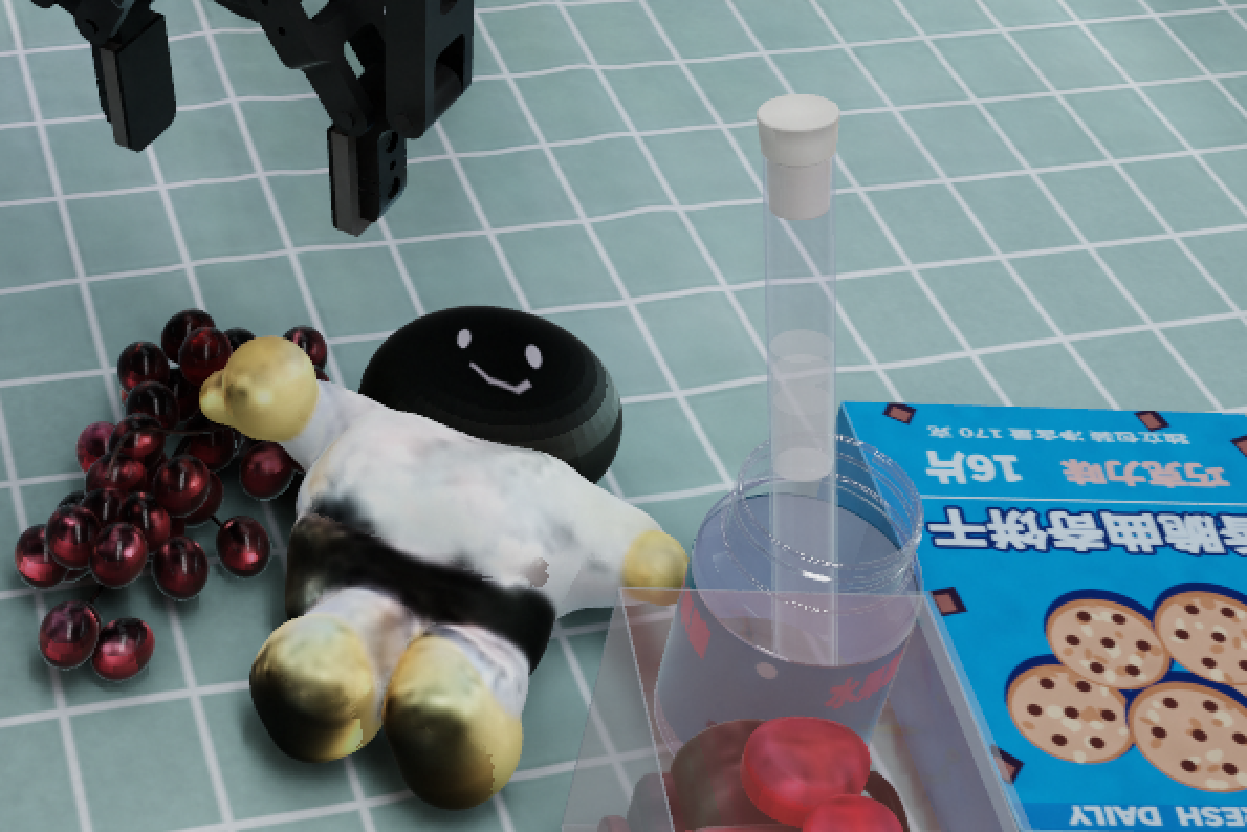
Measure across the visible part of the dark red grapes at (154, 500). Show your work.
Real size ~ 7.1 cm
Opposite edges: (75, 457), (268, 563)
Size in pixels = sqrt((268 - 75)**2 + (563 - 457)**2) = 220 px
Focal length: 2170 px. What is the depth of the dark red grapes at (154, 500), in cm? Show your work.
Distance from the camera = focal length * real size / size in pixels = 2170 * 7.1 / 220 = 70.0 cm
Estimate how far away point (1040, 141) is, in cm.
90.8
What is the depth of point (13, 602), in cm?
67.2
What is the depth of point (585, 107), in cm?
89.5
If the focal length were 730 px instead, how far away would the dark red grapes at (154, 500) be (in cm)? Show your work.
Distance from the camera = focal length * real size / size in pixels = 730 * 7.1 / 220 = 23.6 cm
